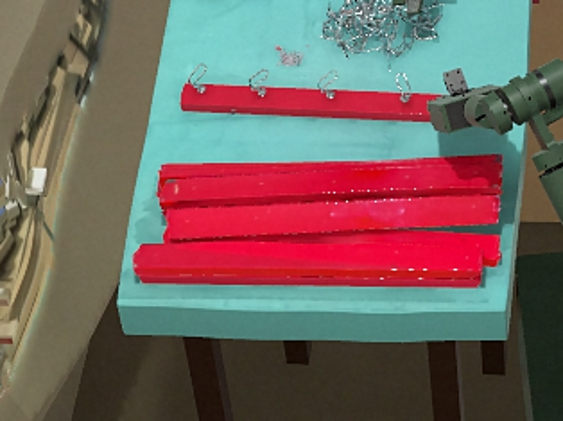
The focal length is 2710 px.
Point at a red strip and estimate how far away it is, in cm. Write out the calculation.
Pixel: (350, 183)
Edge pixels: (159, 193), (502, 177)
Size in the image = sqrt((502 - 159)**2 + (193 - 177)**2) = 343 px
Physical size ~ 47.2 cm
Depth = focal length * physical size / size in the image = 2710 * 47.2 / 343 = 372.9 cm
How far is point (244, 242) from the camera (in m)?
3.693
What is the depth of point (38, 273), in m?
4.041
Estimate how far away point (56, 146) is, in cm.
416.2
